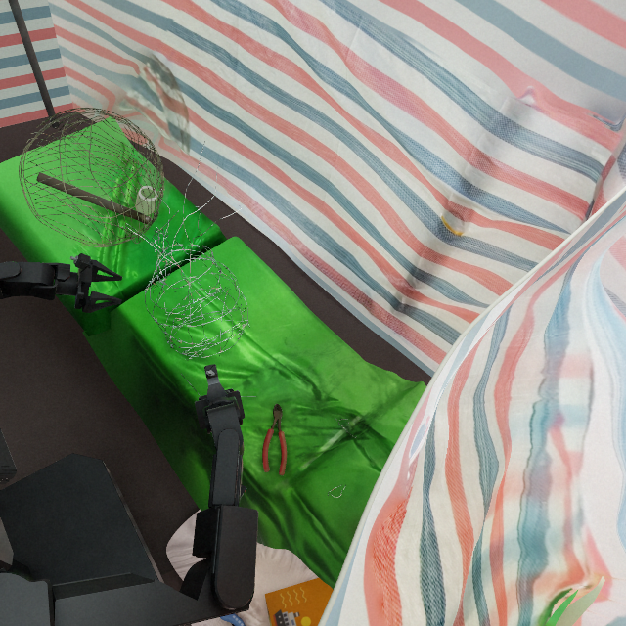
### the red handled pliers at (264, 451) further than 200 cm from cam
No

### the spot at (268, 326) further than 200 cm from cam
No

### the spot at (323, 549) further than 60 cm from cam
Yes

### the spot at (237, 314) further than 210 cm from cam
No

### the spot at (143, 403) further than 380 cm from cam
No

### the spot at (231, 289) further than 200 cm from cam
No

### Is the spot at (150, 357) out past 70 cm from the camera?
Yes

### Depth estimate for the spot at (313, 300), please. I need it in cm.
226 cm

